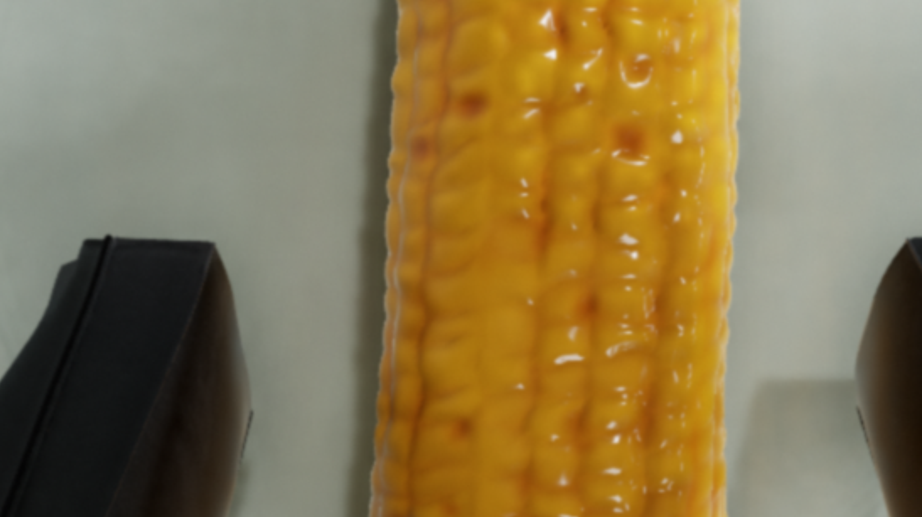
Question: how far do the fingers have to go forward to get to the point at (826, 487)
Answer in millimetres. Number only.
Answer: 6

Question: Is the pointing axis of your fingers within 20mm of the point at (236, 98)?
Answer: No.

Question: How far forward must the end effector still travel before its fingertips draw level with the point at (754, 477)? Answer in millimetres. Number only.
Answer: 7

Question: How far sideways must you move the gripper to be aligned with the point at (826, 487)? Answer in millimetres. Number only. Count right as positive.
Answer: 35

Question: Would the gripper still be short of the point at (236, 98) after advancing 90mm in the direction it points?
Answer: No.

Question: can u tell if the point at (754, 477) is left or right of gripper
Answer: right

